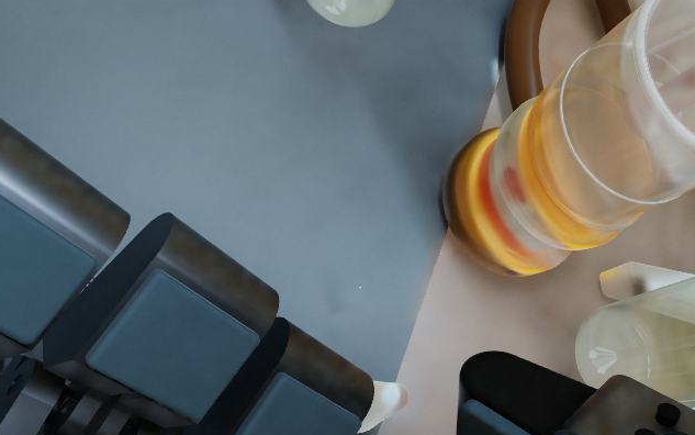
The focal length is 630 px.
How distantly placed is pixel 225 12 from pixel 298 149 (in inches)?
1.91

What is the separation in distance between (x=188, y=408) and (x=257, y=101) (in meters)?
0.110

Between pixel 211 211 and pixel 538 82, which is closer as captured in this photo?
pixel 211 211

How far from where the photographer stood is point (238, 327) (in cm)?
10.5

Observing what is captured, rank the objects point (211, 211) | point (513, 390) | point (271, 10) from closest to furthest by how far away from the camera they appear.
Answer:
point (513, 390) < point (211, 211) < point (271, 10)

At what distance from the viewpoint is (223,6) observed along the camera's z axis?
0.655 feet

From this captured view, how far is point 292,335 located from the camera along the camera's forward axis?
0.116 metres

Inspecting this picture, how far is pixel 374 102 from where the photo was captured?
20.3cm

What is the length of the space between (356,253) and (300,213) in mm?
20

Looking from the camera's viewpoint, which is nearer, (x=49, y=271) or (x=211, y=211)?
(x=49, y=271)

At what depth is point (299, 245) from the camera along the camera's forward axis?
180 millimetres

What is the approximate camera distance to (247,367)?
0.119 m

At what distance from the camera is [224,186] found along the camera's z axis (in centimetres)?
18.0

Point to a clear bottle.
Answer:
(617, 135)

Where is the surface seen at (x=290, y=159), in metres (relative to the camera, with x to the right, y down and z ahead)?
(-0.017, -0.017, 0.188)

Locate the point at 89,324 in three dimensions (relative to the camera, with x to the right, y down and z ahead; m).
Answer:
(-0.041, 0.017, 0.100)

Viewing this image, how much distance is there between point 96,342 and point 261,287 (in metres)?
0.029

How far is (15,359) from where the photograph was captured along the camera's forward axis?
111mm
